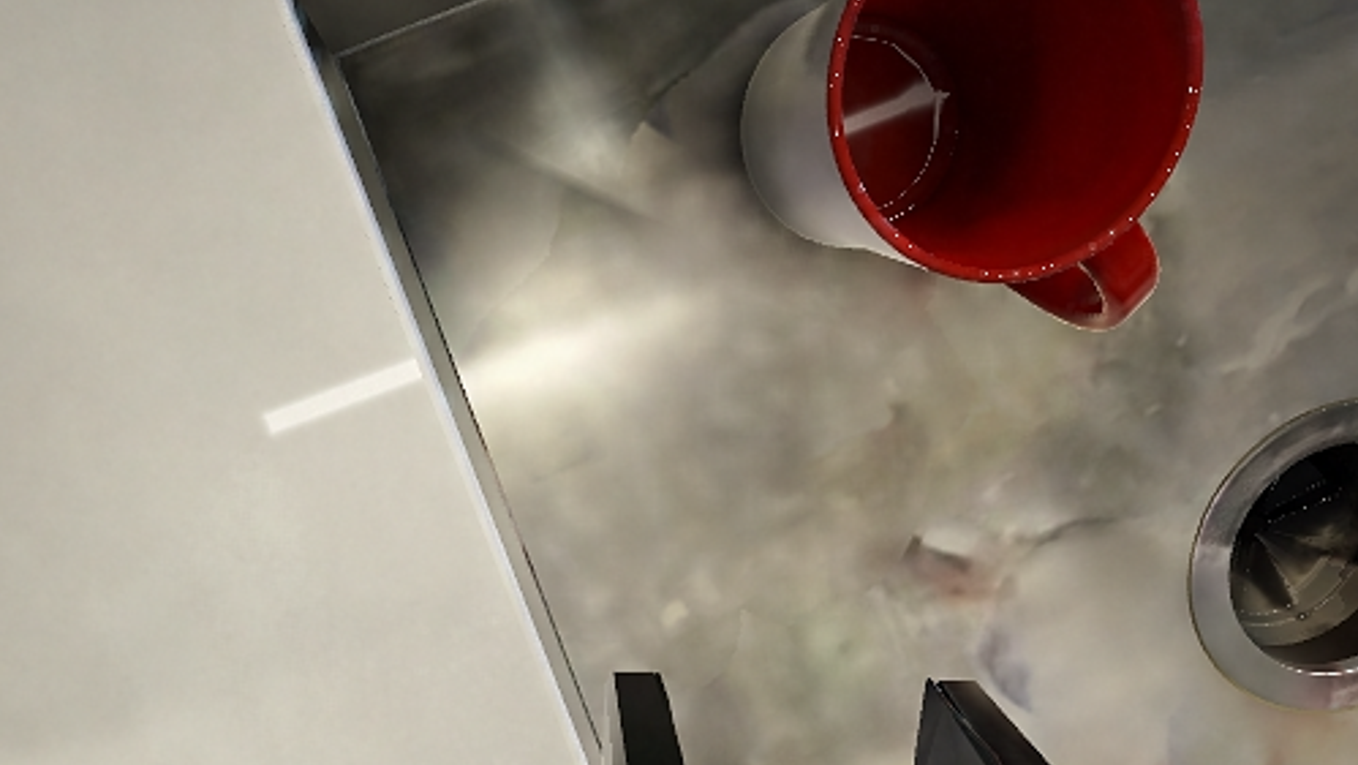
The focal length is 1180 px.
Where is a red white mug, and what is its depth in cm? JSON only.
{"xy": [1030, 161], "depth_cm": 33.0}
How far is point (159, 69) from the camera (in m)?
0.204
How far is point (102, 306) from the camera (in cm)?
21.3
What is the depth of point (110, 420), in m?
0.218
